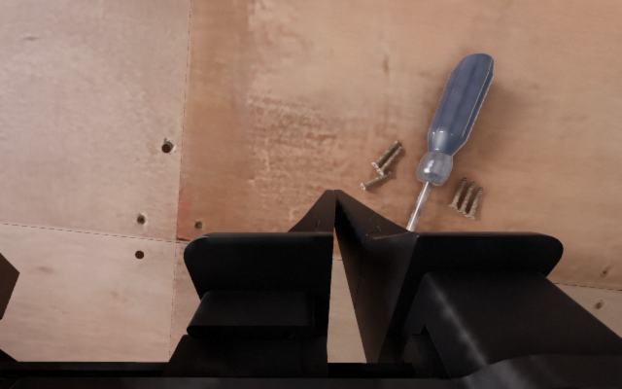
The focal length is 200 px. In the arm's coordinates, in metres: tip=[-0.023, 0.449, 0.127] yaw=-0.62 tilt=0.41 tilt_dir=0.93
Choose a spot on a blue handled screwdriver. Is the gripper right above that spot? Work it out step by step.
Blue handled screwdriver: pixel (430, 171)
Spot straight below the gripper: (324, 191)
Gap right in the image: about 0.078 m
Gap up in the image: about 0.016 m
Image right, in the arm's axes = (cos(yaw), sin(yaw)) = (cos(-0.62), sin(-0.62)) = (0.814, -0.581)
Image up, in the arm's axes = (-sin(yaw), cos(yaw)) = (0.581, 0.814)
Move = gap right * image right + gap up * image up = 0.078 * (0.814, -0.581) + 0.016 * (0.581, 0.814) = (0.073, -0.032) m
New position = tip + move = (-0.023, 0.449) + (0.073, -0.032) = (0.050, 0.417) m
Length of the move = sqrt(0.073^2 + (-0.032)^2) = 0.080 m
Lined up (within 0.02 m)? 0.080 >= 0.02, so no
